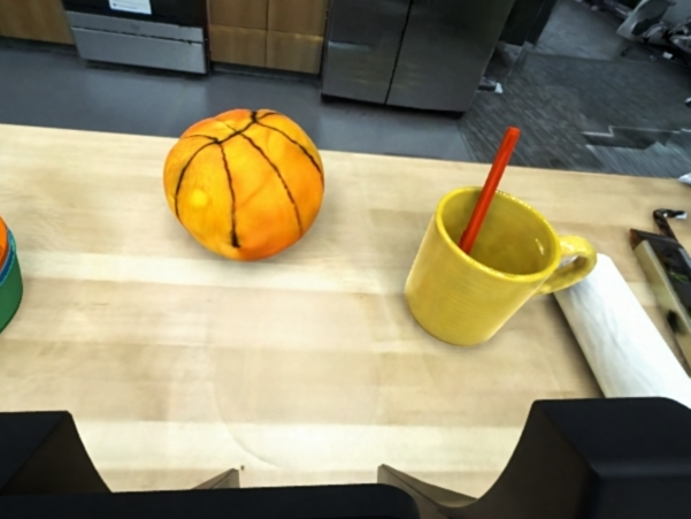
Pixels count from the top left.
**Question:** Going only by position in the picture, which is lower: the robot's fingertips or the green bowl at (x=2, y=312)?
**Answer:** the robot's fingertips

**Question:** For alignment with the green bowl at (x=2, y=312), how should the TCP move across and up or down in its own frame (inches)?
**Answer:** left by 8.3 in, then down by 0.6 in

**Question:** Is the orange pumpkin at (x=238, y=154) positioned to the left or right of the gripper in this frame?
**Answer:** left

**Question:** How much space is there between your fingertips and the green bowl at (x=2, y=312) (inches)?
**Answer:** 10.0 in

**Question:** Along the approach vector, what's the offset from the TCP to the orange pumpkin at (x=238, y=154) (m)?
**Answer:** 0.188 m

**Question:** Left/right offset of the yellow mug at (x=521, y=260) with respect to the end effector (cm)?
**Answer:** right by 16.8 cm

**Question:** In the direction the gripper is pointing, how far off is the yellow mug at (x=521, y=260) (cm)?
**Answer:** 17.2 cm

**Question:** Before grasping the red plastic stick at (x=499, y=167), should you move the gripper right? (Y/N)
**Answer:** Y

